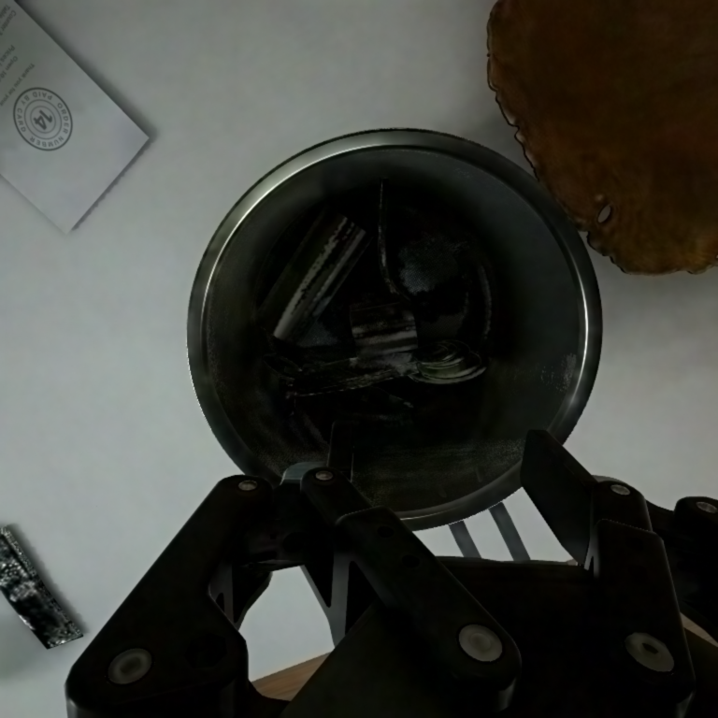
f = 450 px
What's the distance from my viewpoint to pixel <9, 458>?
=> approx. 0.319 m
Tell me how far it is between the black silver strip at pixel <18, 580> and the short metal cylinder at pixel <400, 335>.
=> approx. 0.341 m
Between pixel <212, 308> and pixel <83, 243>, what's the distance?
=> approx. 0.145 m
When you look at this photo, can you tell me which of the two, the short metal cylinder at pixel <400, 335> or the black silver strip at pixel <18, 580>, is positioned farther away from the camera that took it?
=> the black silver strip
What's the distance to pixel <456, 280> from the camera position?
=> approx. 0.287 m
Pixel <635, 596> or pixel <83, 243>, which one's closer?
=> pixel <635, 596>
